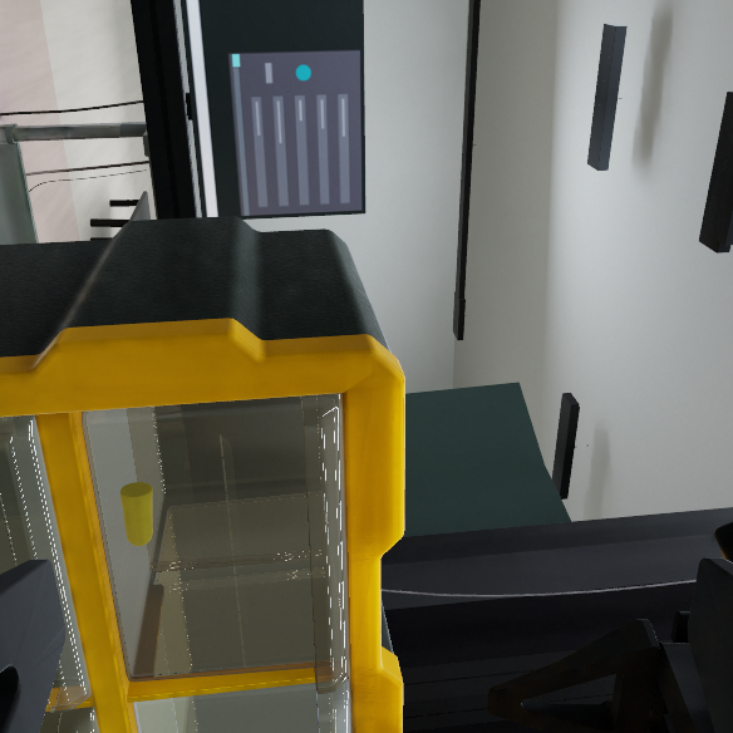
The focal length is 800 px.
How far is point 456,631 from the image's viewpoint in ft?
6.30

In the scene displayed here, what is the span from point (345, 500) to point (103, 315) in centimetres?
9.8

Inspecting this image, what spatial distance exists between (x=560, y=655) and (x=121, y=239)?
4.957ft

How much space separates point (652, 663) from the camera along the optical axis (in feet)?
1.17

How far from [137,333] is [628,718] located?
0.949 feet

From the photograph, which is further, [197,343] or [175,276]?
[175,276]

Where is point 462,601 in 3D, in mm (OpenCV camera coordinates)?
(236, 579, 1980)

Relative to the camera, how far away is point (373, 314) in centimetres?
29.0

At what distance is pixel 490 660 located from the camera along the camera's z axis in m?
1.60

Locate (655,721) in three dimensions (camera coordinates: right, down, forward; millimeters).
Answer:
(133, 163, 372)

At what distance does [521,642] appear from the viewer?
6.169 ft

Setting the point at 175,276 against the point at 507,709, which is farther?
the point at 507,709

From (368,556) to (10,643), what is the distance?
0.18 meters

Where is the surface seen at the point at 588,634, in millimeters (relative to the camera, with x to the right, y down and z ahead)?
(522, 631, 1900)

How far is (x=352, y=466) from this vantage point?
25.8cm

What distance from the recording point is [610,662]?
1.170 ft

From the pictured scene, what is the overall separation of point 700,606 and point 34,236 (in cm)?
183.5

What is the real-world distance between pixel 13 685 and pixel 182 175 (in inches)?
42.78

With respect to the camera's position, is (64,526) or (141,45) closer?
(64,526)

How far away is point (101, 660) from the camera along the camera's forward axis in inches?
11.13

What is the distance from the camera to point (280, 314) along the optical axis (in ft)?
0.89

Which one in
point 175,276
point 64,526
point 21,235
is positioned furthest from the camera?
point 21,235

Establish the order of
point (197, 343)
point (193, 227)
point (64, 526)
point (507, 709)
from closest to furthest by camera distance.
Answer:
point (197, 343) → point (64, 526) → point (193, 227) → point (507, 709)
